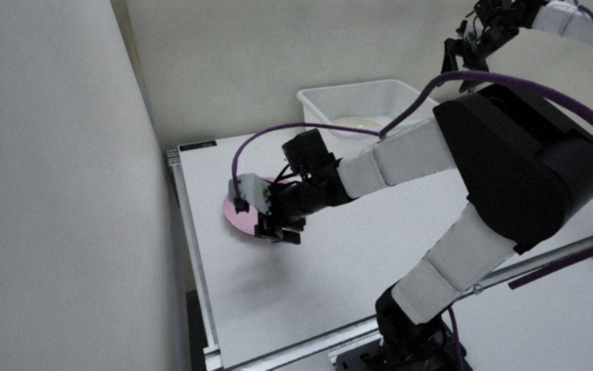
Looking at pixel (592, 203) and pixel (282, 171), what sits nearer the lens is pixel (282, 171).
Comparing pixel (589, 331) with pixel (555, 118), the nearer to the camera is pixel (555, 118).
When pixel (348, 173) and pixel (350, 243) are compared by distance to the camera, the closer is pixel (348, 173).
Pixel (330, 118) has a depth from the camera of 1151 mm.
distance from pixel (350, 243) to pixel (589, 331) is roughly 436 mm
The 3D distance between pixel (592, 203) and pixel (282, 171) comes to 851 mm.
The 3D distance between pixel (348, 173) and pixel (330, 118) comes to 758 mm.
